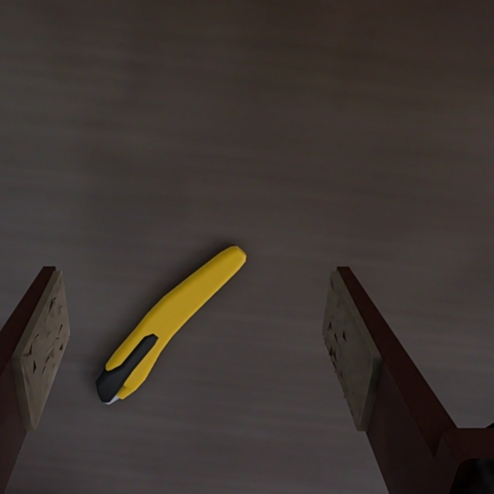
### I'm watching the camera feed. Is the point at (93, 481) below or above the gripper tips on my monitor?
Below.

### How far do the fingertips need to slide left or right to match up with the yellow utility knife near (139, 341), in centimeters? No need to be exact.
Left: 3 centimeters.

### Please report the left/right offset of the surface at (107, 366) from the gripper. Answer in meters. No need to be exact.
Left: 0.04 meters.

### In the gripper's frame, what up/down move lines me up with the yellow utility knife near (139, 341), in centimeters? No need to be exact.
Down: 7 centimeters.

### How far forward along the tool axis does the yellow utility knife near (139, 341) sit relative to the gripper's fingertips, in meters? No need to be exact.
0.07 meters.

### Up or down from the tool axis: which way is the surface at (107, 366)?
Down.

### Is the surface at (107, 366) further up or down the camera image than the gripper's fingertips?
Down.

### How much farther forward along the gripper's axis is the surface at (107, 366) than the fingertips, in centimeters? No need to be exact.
7 centimeters.

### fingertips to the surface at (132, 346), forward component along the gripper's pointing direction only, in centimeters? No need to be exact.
7 centimeters.

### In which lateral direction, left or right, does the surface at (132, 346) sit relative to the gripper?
Left.

